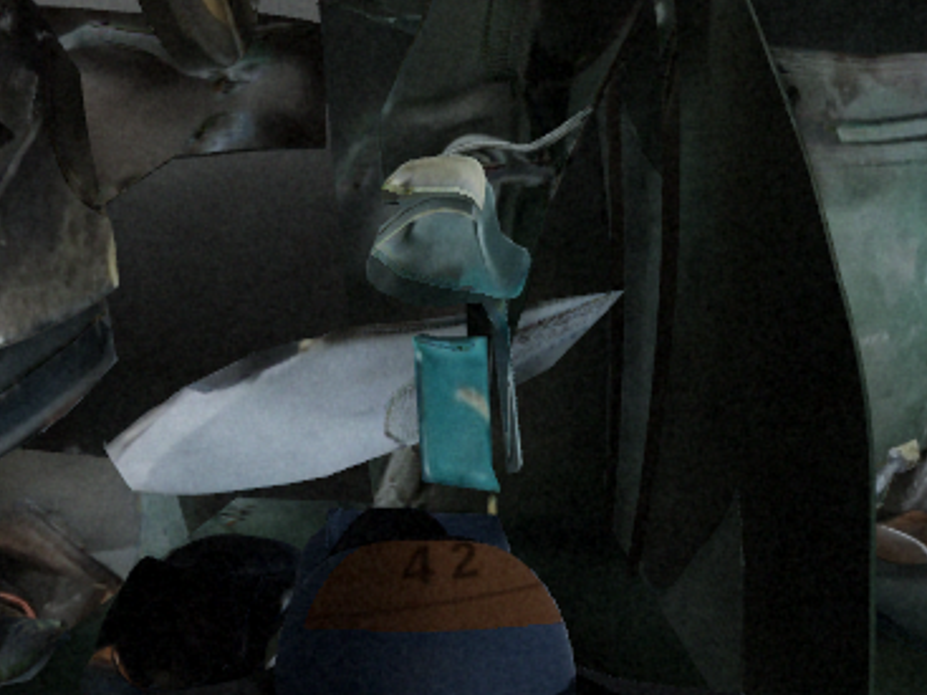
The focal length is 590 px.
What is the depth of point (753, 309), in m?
0.26
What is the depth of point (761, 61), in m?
0.22
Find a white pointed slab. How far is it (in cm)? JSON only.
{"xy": [362, 413], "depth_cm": 49.0}
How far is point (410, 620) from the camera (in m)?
0.11
